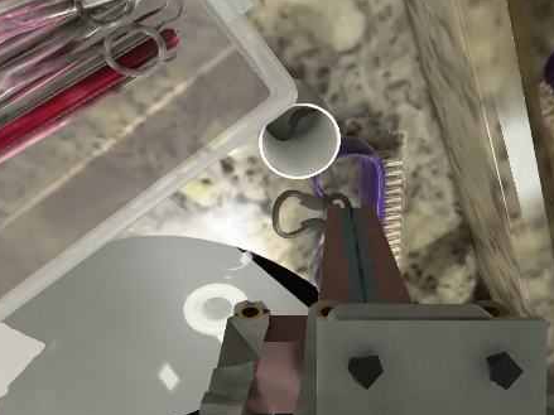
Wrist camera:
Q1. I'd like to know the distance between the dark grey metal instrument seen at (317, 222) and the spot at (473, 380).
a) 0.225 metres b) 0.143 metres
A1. b) 0.143 metres

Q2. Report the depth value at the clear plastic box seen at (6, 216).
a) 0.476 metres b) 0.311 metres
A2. b) 0.311 metres

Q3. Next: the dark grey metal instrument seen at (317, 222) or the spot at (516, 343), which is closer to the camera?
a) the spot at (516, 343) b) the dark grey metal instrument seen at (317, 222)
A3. a) the spot at (516, 343)

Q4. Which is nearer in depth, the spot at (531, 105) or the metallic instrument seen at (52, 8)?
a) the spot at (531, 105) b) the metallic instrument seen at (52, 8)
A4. a) the spot at (531, 105)

